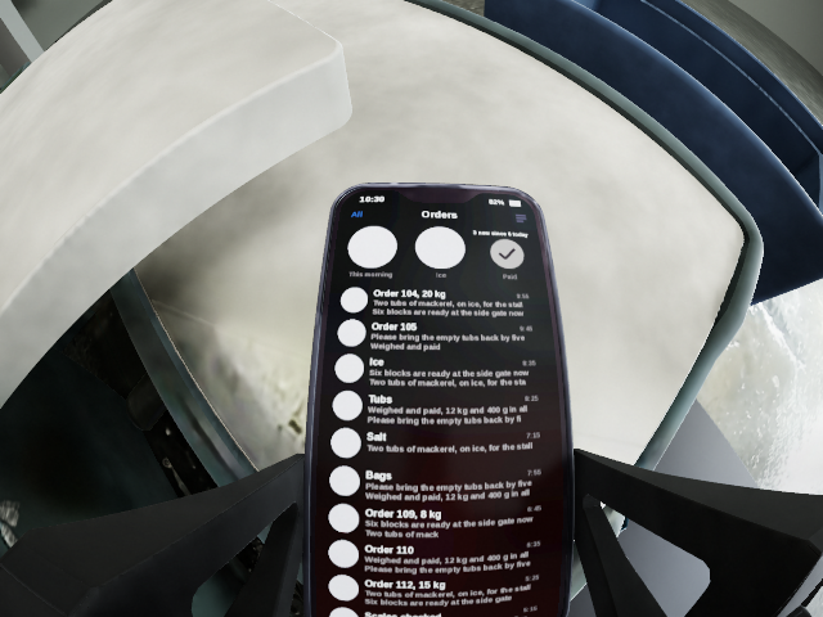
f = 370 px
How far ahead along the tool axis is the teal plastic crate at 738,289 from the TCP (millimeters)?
98

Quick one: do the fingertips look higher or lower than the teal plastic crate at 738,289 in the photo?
lower

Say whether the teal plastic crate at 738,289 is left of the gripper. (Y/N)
N

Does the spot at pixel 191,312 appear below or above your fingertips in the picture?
above

